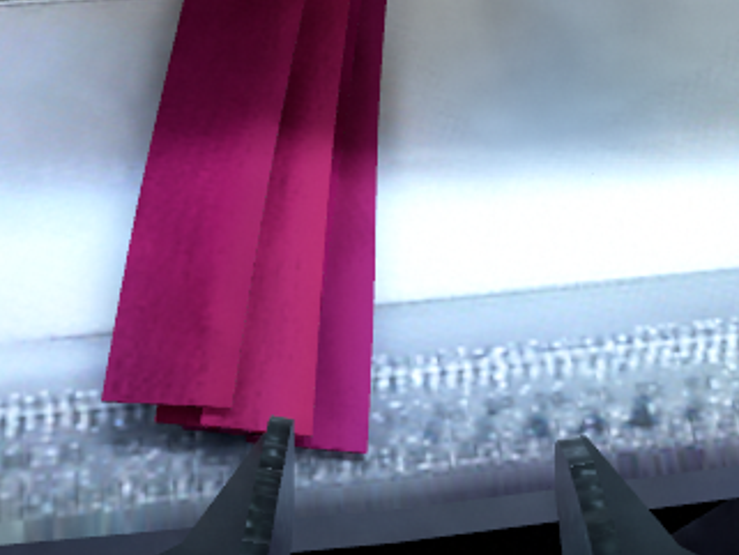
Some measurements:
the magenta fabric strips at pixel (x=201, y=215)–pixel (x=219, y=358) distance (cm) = 2.9
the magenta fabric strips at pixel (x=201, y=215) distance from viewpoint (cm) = 23.9
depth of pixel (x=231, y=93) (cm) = 24.8
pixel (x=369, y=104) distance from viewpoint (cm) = 26.0
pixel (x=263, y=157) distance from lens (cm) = 24.3
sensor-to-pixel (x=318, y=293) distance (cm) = 23.7
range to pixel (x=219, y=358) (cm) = 22.9
